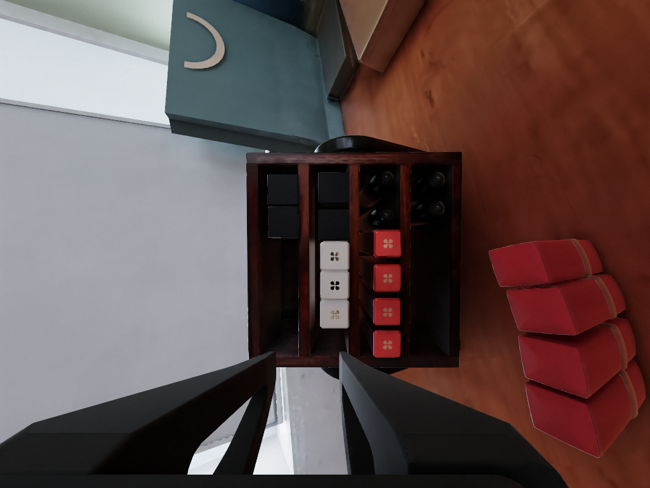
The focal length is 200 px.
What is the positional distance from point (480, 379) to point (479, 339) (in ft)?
0.121

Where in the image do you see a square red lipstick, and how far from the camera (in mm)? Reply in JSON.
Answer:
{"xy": [635, 396], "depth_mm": 103}

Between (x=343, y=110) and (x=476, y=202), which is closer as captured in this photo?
(x=476, y=202)

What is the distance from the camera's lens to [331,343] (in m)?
0.174

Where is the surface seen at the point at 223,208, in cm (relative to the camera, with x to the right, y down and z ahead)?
(-17.8, -6.2, 35.6)

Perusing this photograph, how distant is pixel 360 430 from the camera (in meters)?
0.072

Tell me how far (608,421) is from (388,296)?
107mm

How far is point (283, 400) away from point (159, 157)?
0.444 m

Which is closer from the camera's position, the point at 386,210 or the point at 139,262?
the point at 386,210

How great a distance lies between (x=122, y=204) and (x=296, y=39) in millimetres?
462

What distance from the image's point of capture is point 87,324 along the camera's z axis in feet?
0.850

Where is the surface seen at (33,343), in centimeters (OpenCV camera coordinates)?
(-34.2, 11.7, 23.9)

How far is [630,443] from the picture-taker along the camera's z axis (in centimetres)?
11.9

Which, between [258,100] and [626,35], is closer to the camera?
[626,35]

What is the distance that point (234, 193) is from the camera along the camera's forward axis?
371 mm

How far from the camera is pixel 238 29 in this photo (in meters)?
0.375

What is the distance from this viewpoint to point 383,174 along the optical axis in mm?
150

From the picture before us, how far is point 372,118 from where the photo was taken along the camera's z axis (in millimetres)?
326
